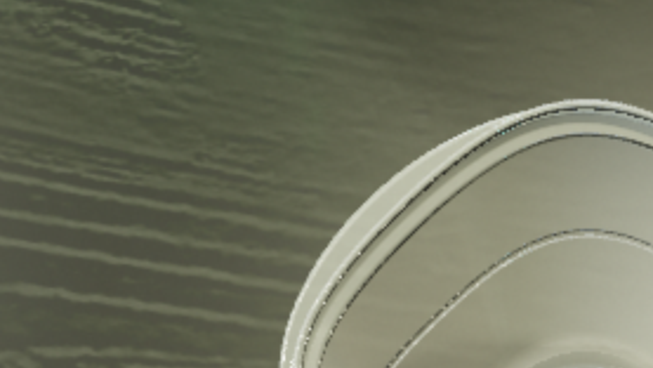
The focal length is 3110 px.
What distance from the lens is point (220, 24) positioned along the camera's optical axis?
3.357ft

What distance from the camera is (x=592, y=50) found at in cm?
101.8

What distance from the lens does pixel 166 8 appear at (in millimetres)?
1026

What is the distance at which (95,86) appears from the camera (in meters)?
1.010

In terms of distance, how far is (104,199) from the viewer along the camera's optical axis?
988 mm

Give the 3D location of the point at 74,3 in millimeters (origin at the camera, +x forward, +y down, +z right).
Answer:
(1027, -59, -83)

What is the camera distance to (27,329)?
3.160 feet

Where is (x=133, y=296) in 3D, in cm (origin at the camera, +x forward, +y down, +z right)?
(96.9, 3.5, -6.0)

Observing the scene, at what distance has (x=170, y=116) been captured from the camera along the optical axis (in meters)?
1.004

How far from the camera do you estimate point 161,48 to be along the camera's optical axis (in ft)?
3.340

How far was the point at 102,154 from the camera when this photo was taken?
99.7 centimetres
